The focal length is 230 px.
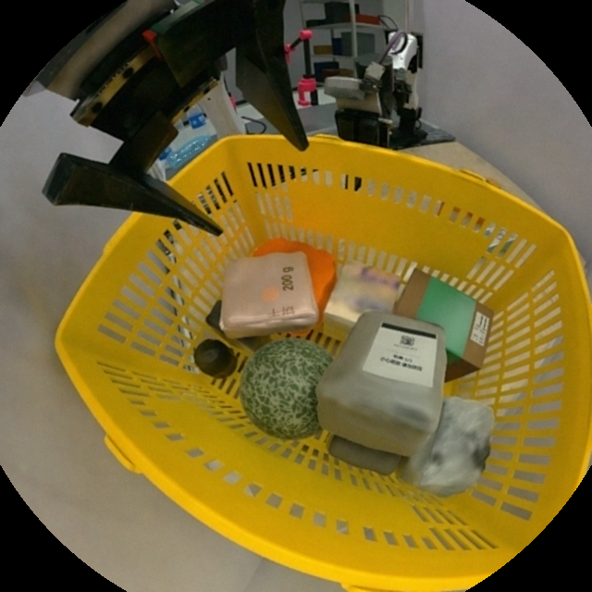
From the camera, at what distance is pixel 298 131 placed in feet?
0.43

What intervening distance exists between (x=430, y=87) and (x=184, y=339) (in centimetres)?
127.6

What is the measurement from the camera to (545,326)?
0.455 feet

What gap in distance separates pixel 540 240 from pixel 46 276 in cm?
53.0

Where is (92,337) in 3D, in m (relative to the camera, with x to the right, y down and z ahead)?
(-0.201, 0.041, 0.167)

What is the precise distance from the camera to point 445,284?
260mm

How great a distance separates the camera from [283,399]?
0.660 feet

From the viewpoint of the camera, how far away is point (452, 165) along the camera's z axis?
57.3 cm

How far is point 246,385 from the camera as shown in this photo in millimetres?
224

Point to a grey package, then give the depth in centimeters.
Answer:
[394, 364], 17.9 centimeters

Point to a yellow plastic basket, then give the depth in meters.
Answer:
(339,213), 0.277 meters

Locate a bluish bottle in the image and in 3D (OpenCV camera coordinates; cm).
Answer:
[186,151], at (-41.2, -54.4, 69.9)

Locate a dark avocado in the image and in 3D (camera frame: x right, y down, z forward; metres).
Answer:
[214, 365], at (-0.108, 0.092, 0.286)

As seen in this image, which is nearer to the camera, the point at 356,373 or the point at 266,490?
the point at 266,490

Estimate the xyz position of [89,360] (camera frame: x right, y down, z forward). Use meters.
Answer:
(-0.184, 0.057, 0.146)

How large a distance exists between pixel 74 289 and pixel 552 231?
1.769 feet

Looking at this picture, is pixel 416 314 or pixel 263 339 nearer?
pixel 416 314

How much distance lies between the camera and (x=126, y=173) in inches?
3.65

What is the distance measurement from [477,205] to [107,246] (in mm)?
371

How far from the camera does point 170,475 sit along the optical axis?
84 mm
